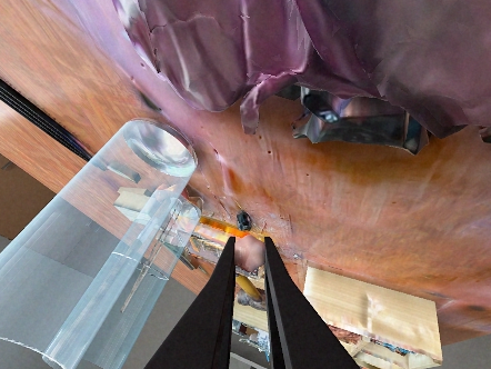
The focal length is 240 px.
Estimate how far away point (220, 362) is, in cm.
9.8
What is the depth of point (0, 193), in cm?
139.6
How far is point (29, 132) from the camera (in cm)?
29.1
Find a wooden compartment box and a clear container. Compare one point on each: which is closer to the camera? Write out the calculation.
Wooden compartment box: pixel (396, 308), depth ≈ 26.5 cm
Clear container: pixel (22, 308), depth ≈ 10.7 cm
Depths: 10.7 < 26.5
Closer: clear container
